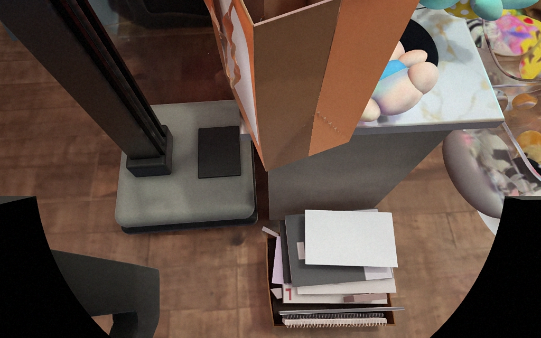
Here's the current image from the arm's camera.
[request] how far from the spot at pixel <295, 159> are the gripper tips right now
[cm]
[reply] 44.8
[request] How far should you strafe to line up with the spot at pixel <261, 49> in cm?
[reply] 2.2 left
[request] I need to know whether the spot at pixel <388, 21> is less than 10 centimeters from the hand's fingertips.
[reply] No
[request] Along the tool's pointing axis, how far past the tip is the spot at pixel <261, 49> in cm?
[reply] 19.8
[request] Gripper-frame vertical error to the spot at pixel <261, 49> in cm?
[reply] 13.6 up
